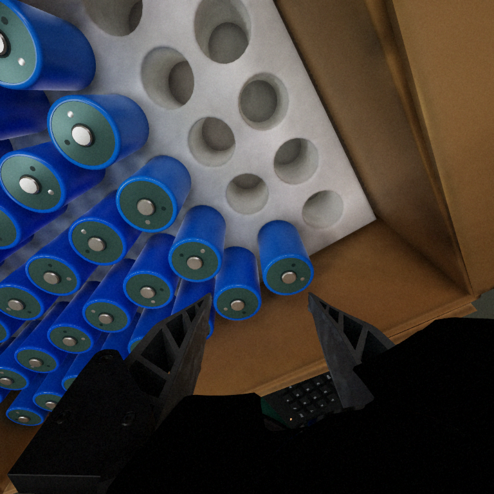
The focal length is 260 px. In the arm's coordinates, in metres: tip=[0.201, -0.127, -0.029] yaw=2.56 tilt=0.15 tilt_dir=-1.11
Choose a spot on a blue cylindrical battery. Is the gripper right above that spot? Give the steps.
Blue cylindrical battery: pixel (276, 237)
Going straight down, the gripper lands at: (266, 267)
Gap right in the picture ≈ 0.006 m
Gap up in the picture ≈ 0.017 m
Picture right, in the arm's axes = (cos(yaw), sin(yaw)) = (cos(2.56), sin(2.56)) = (-0.836, 0.549)
Picture up, in the arm's axes = (-sin(yaw), cos(yaw)) = (-0.549, -0.836)
Move = gap right · picture right + gap up · picture up = 0.006 · (-0.836, 0.549) + 0.017 · (-0.549, -0.836) = (-0.014, -0.011) m
Target = tip + move = (0.201, -0.127) + (-0.014, -0.011) = (0.187, -0.138) m
Length of the move = √((-0.014)² + (-0.011)²) = 0.018 m
Lined up (within 0.02 m)? 0.018 < 0.02, so yes
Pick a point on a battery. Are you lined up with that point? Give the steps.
Battery: pixel (146, 281)
Going straight down, the gripper lands at: (266, 267)
Gap right in the picture ≈ -0.091 m
Gap up in the picture ≈ -0.011 m
Picture right, in the arm's axes = (cos(yaw), sin(yaw)) = (cos(2.56), sin(2.56)) = (-0.836, 0.549)
Picture up, in the arm's axes = (-sin(yaw), cos(yaw)) = (-0.549, -0.836)
Move = gap right · picture right + gap up · picture up = -0.091 · (-0.836, 0.549) + (-0.011) · (-0.549, -0.836) = (0.082, -0.041) m
Target = tip + move = (0.201, -0.127) + (0.082, -0.041) = (0.283, -0.168) m
Length of the move = √(0.082² + (-0.041)²) = 0.092 m
Lined up (within 0.02 m)? 0.092 ≥ 0.02, so no
